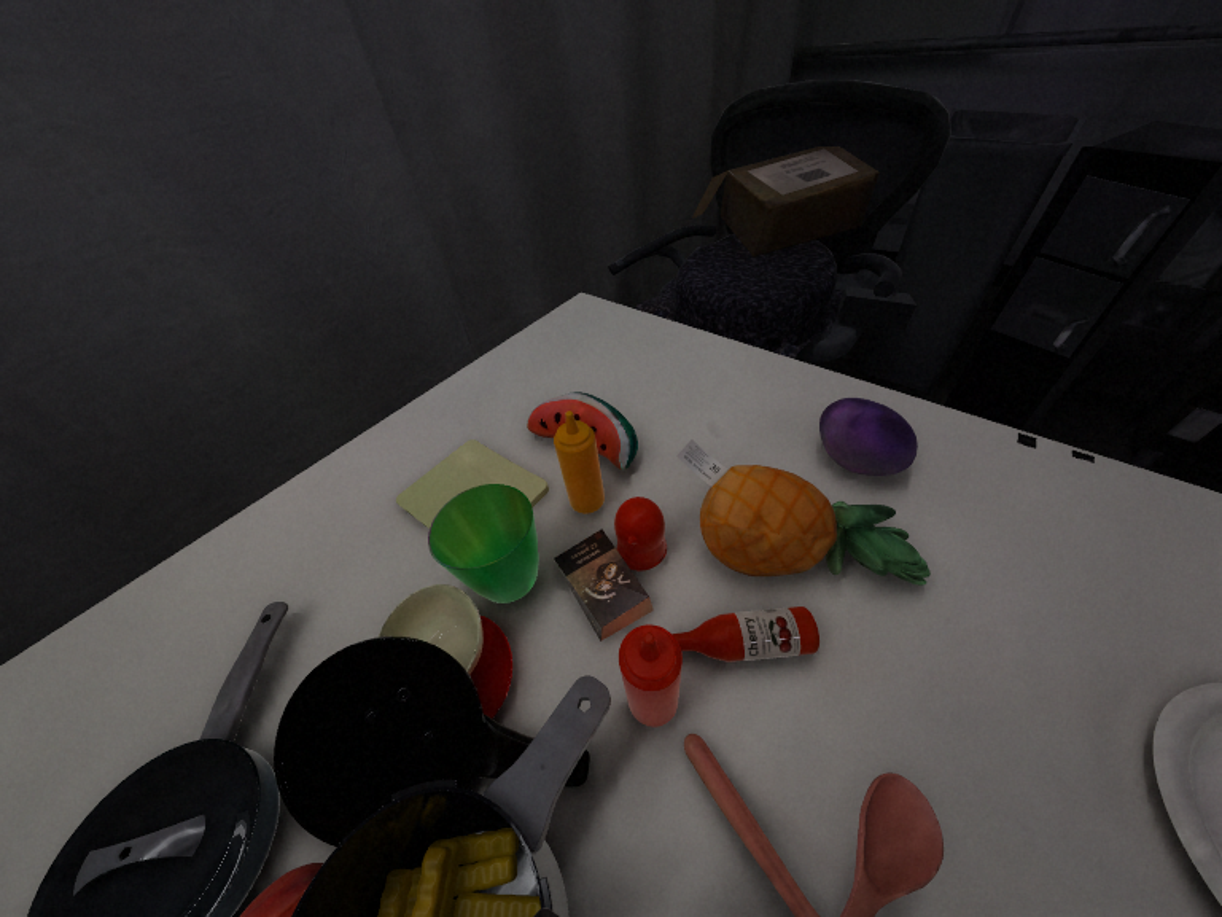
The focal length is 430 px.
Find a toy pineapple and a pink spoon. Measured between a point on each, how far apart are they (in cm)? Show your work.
Toy pineapple: at (785, 522), depth ≈ 30.9 cm
Pink spoon: at (896, 833), depth ≈ 19.4 cm
Difference in the image plane ≈ 12.2 cm
Depth difference = 30.9 − 19.4 = 11.5 cm
Distance = √(difference in the image plane² + depth difference²) = √(12.2² + 11.5²) = 16.8 cm
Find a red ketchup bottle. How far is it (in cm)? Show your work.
Location: (654, 653)
Opposite edges: (622, 675), (680, 675)
Size in pixels = 680 − 622 = 58 px
Actual size ≈ 3.1 cm
Depth = focal length × actual size ÷ size in pixels = 430 × 3.1 ÷ 58 = 23.0 cm
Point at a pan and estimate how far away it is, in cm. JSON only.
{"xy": [237, 691], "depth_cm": 30.6}
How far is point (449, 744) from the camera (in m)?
0.271
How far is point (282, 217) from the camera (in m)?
0.562
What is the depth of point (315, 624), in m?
0.363
